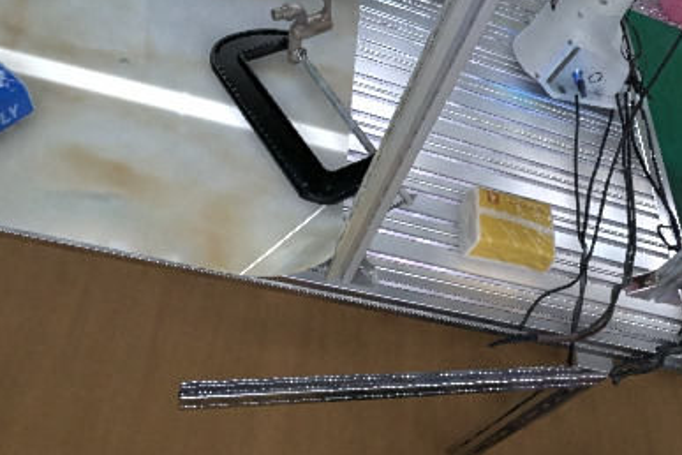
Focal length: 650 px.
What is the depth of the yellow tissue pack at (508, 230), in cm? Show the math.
Actual span ~ 13.3 cm
Endpoints: (456, 219), (554, 241)
Apparent span = sqrt((554 - 456)**2 + (241 - 219)**2) = 100 px
Distance from the camera = focal length * actual span / apparent span = 650 * 13.3 / 100 = 86.5 cm
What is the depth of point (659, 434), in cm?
178.5
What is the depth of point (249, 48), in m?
0.881
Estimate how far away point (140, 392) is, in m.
1.359
